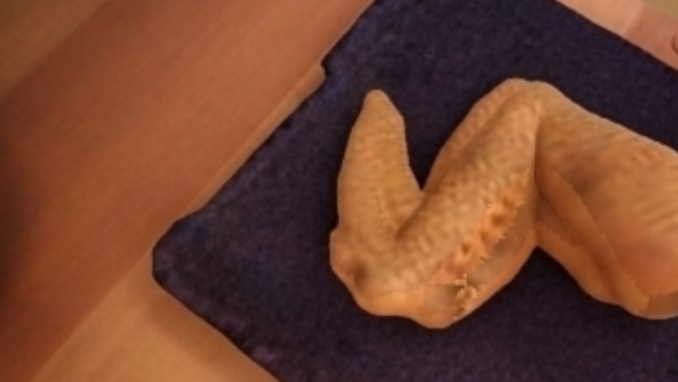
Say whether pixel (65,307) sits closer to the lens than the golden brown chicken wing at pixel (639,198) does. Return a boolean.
false

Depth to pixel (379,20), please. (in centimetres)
13.7 centimeters

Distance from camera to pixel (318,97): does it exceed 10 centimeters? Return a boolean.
true

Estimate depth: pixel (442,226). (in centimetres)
9.9 centimeters

